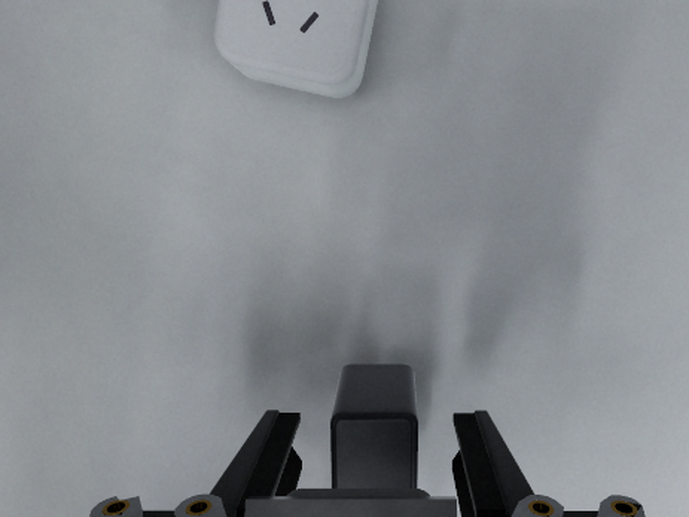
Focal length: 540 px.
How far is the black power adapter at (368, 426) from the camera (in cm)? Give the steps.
Real size: about 2.9 cm
Edge pixels: (330, 426), (417, 426)
Apparent size = 417 - 330 = 87 px
Depth = focal length * real size / apparent size = 540 * 2.9 / 87 = 18.0 cm
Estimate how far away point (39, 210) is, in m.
0.227
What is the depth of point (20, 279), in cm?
23.2
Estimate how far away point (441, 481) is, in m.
0.249
